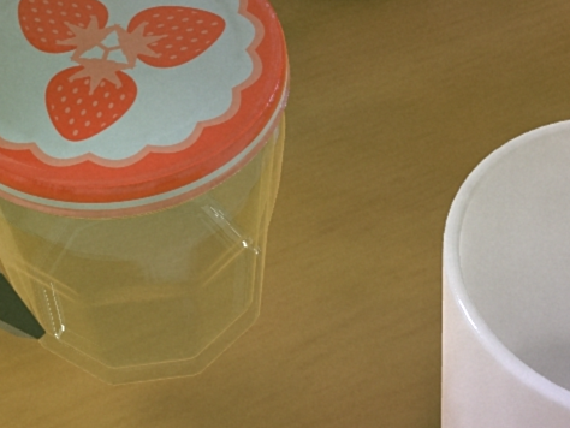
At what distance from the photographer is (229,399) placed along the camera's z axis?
339 millimetres

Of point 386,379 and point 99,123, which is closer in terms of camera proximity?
point 99,123

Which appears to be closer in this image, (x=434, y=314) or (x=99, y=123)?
(x=99, y=123)

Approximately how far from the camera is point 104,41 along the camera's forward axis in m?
0.278

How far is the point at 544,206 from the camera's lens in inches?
11.58

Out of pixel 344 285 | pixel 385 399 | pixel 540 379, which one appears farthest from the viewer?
pixel 344 285

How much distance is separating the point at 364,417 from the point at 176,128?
114 millimetres

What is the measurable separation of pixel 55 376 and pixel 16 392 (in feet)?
0.039

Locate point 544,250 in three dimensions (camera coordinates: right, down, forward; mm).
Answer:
(65, 9, 307)

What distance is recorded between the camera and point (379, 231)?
0.376m

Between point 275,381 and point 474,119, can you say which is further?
point 474,119

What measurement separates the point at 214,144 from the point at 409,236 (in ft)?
0.427

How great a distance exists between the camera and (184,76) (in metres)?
0.271

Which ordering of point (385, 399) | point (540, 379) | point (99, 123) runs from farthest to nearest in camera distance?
point (385, 399) → point (99, 123) → point (540, 379)

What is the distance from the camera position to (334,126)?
0.404m

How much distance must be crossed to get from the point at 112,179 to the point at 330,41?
0.632 feet

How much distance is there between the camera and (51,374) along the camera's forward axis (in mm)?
344

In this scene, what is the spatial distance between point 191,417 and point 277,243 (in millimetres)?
65

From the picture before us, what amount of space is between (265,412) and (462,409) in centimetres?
7.8

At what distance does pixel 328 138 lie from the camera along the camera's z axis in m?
0.401

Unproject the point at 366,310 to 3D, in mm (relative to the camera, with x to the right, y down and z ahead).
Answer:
(24, 29, 357)

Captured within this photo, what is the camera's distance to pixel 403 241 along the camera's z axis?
0.373m

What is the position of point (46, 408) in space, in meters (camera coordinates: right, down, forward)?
(-0.067, 0.054, 0.338)
